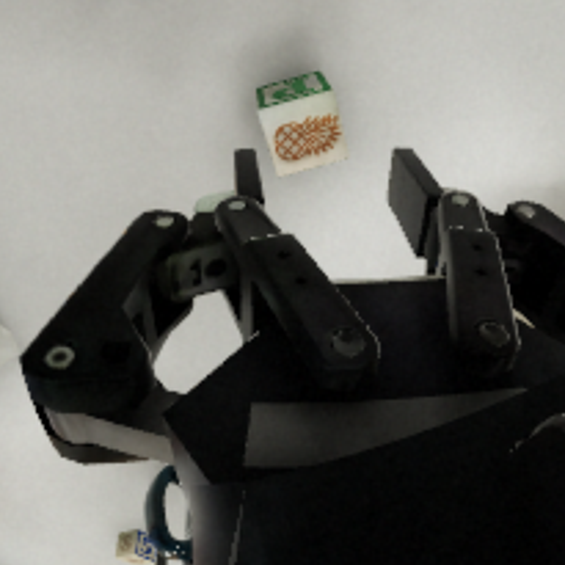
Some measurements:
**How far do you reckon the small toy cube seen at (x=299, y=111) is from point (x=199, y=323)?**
Around 14.3 centimetres.

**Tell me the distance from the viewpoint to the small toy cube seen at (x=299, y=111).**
The small toy cube seen at (x=299, y=111) sits about 17.4 centimetres away.

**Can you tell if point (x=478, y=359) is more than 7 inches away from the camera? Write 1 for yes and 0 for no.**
0

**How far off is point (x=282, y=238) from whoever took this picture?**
10.2 centimetres or so.

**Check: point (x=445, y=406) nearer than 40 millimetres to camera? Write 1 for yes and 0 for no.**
0

